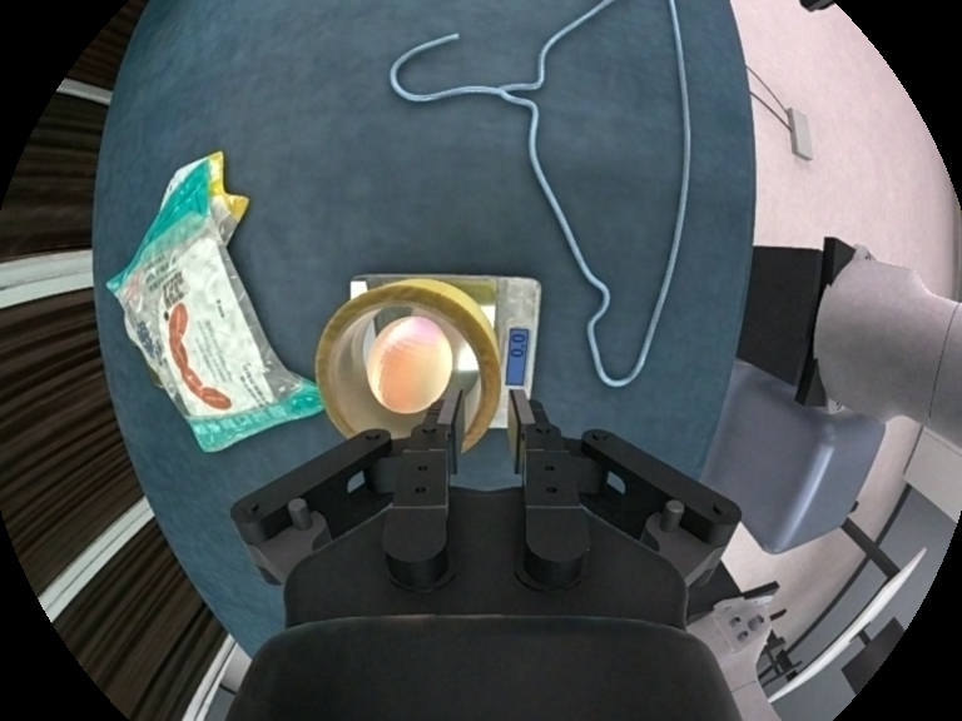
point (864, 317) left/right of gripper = Right.
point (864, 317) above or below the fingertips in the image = Above.
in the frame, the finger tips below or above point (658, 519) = Above.
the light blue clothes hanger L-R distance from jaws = Right by 5.8 cm.
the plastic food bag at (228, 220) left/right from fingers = Left by 20.3 cm.
